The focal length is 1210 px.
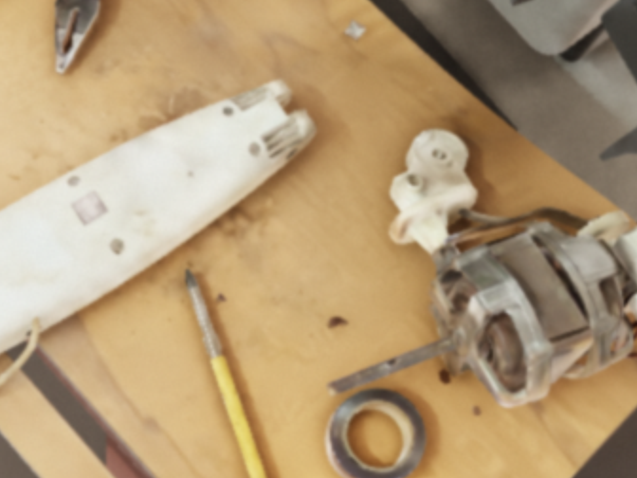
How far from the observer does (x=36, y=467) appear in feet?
2.25

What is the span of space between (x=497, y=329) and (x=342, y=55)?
227 mm

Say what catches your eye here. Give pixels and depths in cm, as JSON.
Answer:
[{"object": "grey motor", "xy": [520, 313], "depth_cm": 67.7}, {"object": "black insulation tape roll", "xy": [408, 459], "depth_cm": 71.2}, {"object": "pink handled pliers", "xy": [71, 0], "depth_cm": 76.5}, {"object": "white plastic housing", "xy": [67, 234], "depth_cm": 67.8}]

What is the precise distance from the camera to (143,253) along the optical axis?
0.70 meters

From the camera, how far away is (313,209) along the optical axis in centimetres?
77.0

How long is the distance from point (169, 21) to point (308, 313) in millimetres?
216

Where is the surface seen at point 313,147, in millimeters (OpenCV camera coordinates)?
(-3, -60, 784)

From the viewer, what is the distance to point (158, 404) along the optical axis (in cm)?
71.1

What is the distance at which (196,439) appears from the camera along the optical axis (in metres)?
0.71

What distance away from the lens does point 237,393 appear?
2.371ft

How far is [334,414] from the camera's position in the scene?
2.350 feet

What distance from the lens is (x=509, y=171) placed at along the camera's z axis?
805 millimetres

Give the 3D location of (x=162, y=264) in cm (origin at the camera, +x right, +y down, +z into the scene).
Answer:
(-9.7, 1.6, 73.9)
